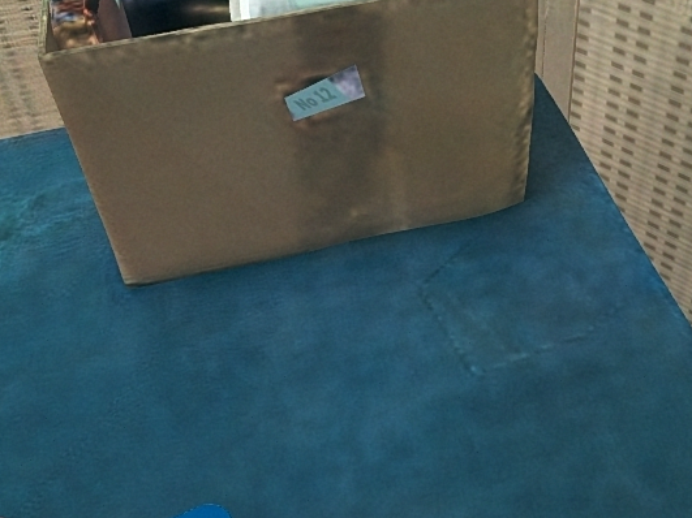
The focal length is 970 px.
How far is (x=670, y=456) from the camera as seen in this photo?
432 mm

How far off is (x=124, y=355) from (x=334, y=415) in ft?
0.390

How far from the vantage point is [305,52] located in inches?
17.57

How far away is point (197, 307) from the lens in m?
0.522

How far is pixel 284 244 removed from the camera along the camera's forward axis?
21.08 inches

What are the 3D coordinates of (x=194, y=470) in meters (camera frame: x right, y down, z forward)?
(-0.070, 0.098, 0.449)

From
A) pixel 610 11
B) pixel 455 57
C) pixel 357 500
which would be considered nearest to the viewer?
pixel 357 500

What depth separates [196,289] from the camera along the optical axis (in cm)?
53.2

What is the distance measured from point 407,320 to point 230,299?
0.098 metres

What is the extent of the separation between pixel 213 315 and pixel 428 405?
0.129m

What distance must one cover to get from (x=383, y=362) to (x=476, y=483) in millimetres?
82

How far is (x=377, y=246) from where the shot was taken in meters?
0.543

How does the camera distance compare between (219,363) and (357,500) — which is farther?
(219,363)

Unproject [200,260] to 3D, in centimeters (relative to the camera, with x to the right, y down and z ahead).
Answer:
(-8.0, 0.1, 53.2)

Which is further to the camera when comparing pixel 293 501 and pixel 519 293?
pixel 519 293

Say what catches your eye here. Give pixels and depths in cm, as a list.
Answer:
- brown cardboard box (243, 178): 49.6 cm

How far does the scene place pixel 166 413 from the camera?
1.556 ft

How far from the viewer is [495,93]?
1.603ft
